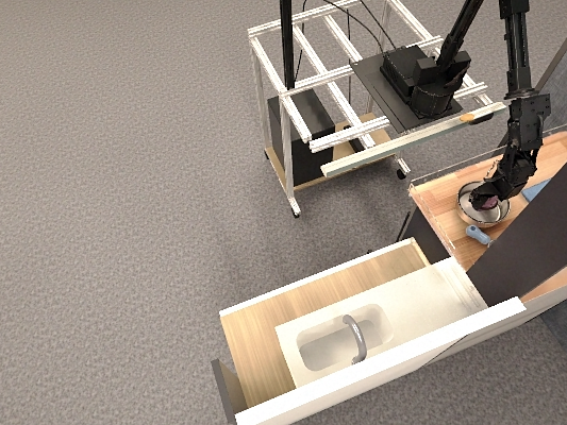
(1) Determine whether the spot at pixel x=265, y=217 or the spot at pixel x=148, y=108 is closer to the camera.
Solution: The spot at pixel x=265, y=217, by the look of it.
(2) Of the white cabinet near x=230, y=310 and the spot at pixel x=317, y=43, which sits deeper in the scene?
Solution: The spot at pixel x=317, y=43, it's more distant.
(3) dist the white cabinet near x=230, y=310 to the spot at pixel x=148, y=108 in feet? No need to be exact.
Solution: Around 4 feet.
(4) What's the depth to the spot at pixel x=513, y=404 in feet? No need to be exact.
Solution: Somewhere near 4 feet.
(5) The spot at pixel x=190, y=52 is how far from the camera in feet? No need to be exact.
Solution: It's roughly 7 feet from the lens.
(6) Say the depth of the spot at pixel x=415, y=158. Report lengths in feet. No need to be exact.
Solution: Roughly 5 feet from the viewpoint.
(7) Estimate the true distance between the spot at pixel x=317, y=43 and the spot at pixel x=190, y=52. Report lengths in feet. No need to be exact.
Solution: Best guess: 2 feet.
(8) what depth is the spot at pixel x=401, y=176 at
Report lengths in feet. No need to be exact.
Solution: 5 feet from the camera.
